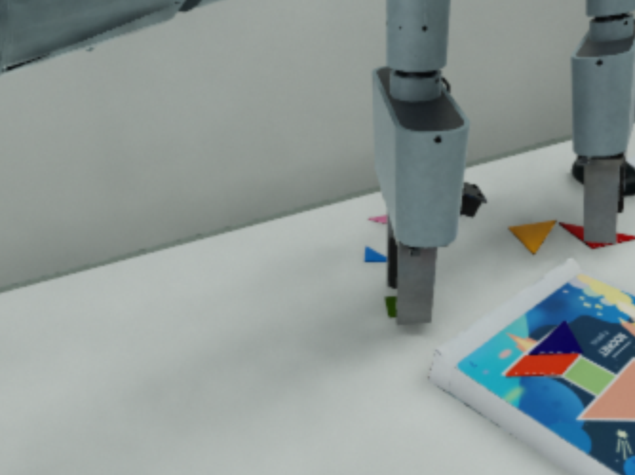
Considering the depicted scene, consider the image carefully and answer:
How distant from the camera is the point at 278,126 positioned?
206.2 centimetres

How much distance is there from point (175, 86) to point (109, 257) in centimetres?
59.3

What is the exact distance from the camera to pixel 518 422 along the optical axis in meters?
0.39

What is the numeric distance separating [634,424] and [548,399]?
55 mm

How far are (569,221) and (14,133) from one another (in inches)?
61.52

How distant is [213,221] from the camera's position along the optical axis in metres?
2.10

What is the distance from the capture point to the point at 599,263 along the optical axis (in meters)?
0.57

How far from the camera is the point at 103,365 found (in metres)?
0.49

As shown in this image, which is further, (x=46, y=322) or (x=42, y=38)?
(x=46, y=322)

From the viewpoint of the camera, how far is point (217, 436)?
41.3cm

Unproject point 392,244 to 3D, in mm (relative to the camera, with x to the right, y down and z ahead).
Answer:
(67, 7, 522)

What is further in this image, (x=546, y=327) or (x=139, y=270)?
(x=139, y=270)

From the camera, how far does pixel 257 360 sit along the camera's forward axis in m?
0.48

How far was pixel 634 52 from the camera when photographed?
0.47 metres

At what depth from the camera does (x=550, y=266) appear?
574mm

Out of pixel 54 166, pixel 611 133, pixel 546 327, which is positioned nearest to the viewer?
pixel 546 327

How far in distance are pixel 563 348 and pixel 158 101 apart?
1.64 m

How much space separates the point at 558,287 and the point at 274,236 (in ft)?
0.99

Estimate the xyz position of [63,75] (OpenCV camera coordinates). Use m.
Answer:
(-0.689, -0.437, 1.712)

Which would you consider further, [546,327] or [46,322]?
[46,322]

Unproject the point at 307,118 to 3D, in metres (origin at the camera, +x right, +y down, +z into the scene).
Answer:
(-0.032, -0.404, 2.098)

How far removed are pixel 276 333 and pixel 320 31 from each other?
1.66m

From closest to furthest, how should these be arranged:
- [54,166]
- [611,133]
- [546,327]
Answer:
[546,327]
[611,133]
[54,166]
